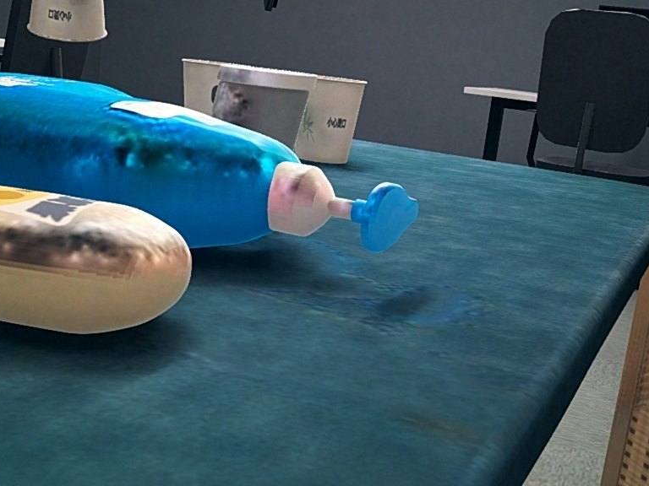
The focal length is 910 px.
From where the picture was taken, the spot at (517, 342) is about 37.3 centimeters away.
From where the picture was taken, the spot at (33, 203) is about 31.7 centimeters away.
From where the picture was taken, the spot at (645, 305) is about 134.8 centimeters away.
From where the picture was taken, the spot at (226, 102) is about 60.9 centimeters away.
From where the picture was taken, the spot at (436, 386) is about 31.2 centimeters away.
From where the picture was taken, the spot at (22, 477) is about 21.6 centimeters away.
